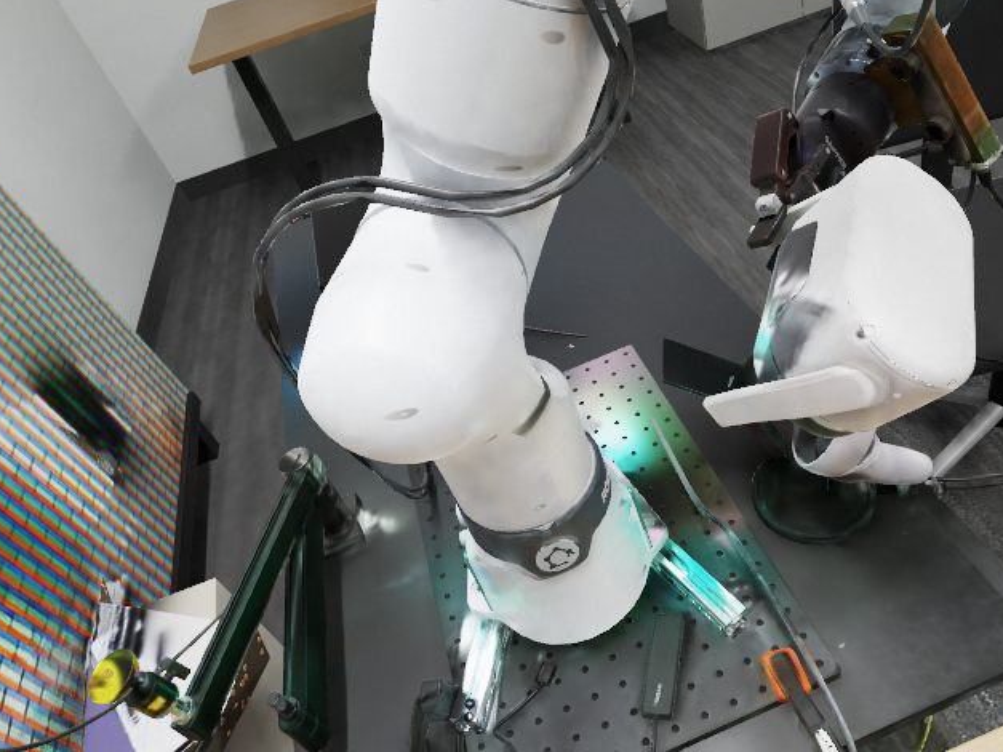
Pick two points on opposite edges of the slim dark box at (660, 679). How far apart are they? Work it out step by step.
Actual span ≈ 8.7 cm
Opposite edges: (655, 719), (669, 614)
Span in the image = sqrt((669 - 655)^2 + (719 - 614)^2) = 106 px
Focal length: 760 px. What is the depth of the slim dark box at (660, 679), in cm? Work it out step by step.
Depth = focal length * actual span / span in the image = 760 * 8.7 / 106 = 62.4 cm
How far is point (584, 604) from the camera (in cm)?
61.3
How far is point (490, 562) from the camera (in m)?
0.60
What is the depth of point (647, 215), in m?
1.17
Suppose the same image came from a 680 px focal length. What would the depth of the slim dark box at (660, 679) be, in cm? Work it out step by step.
Depth = focal length * actual span / span in the image = 680 * 8.7 / 106 = 55.8 cm
